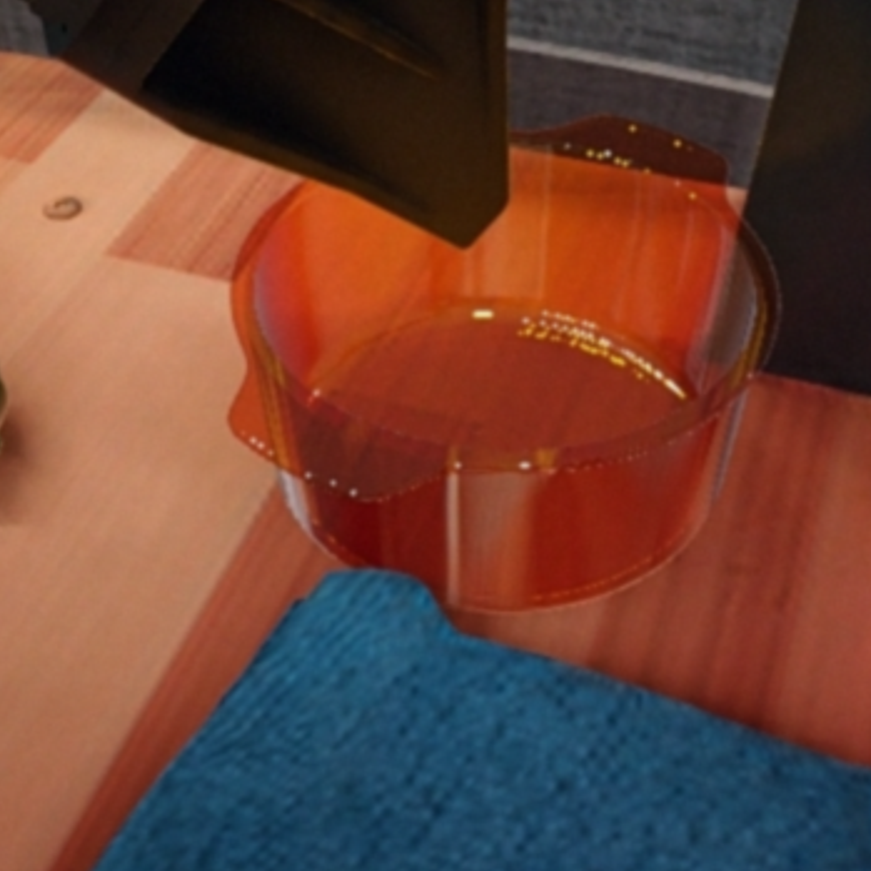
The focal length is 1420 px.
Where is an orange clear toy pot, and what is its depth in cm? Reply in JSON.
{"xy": [507, 465], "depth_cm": 18.9}
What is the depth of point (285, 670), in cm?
20.1
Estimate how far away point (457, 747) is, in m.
0.19
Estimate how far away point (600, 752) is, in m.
0.19
